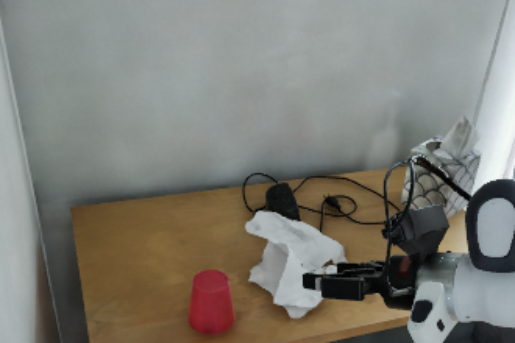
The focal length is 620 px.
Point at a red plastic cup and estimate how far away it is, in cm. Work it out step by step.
Pixel: (216, 315)
Opposite edges: (211, 269), (211, 333)
Apparent size = 333 - 269 = 64 px
Real size: about 10.2 cm
Depth = focal length * real size / apparent size = 620 * 10.2 / 64 = 98.8 cm
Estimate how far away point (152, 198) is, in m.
1.304
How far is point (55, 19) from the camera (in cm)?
108.2
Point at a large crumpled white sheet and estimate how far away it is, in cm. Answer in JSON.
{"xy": [284, 237], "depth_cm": 116.3}
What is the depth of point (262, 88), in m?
1.284
